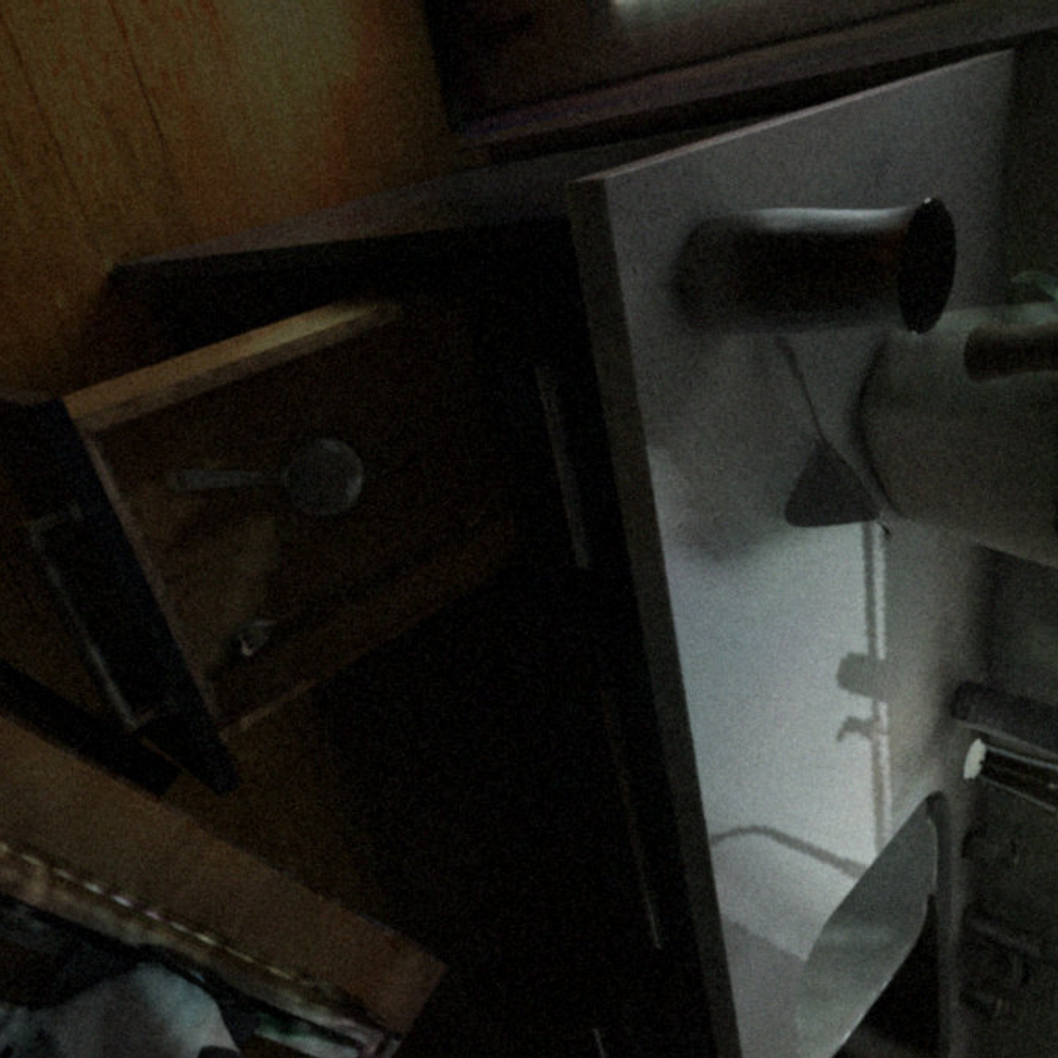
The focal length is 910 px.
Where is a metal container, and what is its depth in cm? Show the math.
Pixel: (858, 265)
Endpoints: (679, 269), (954, 266)
Size in pixels = sqrt((954 - 679)**2 + (269 - 266)**2) = 275 px
Real size ~ 17.5 cm
Depth = focal length * real size / size in pixels = 910 * 17.5 / 275 = 57.9 cm
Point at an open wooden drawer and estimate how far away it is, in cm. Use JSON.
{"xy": [346, 371], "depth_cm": 81.8}
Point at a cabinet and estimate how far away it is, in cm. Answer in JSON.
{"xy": [554, 949], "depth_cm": 124.8}
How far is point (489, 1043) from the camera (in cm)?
166.7
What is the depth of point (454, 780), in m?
1.214
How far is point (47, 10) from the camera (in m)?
1.112
